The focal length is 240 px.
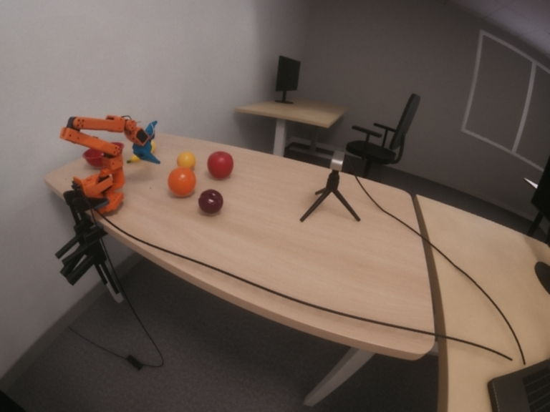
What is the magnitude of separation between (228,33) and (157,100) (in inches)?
31.25

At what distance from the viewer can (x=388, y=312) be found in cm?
33.0

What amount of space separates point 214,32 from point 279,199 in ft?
4.509

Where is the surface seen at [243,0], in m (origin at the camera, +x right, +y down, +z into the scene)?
(-0.245, -1.584, 1.339)

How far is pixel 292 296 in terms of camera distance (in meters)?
0.351

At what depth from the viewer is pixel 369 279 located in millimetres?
392

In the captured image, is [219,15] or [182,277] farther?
[219,15]

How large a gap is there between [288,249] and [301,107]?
1.988 m

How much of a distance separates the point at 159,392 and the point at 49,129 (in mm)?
1123

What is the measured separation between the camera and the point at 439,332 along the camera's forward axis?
0.307m

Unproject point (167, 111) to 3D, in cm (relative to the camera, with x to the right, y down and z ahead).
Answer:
(-60.9, -53.6, 117.9)

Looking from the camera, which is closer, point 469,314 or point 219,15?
point 469,314

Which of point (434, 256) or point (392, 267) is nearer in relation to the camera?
point (392, 267)

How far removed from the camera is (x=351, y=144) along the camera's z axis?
217.7cm

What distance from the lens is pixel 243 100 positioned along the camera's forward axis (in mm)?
1928

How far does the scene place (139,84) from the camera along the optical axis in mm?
928

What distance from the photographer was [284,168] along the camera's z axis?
2.549 feet
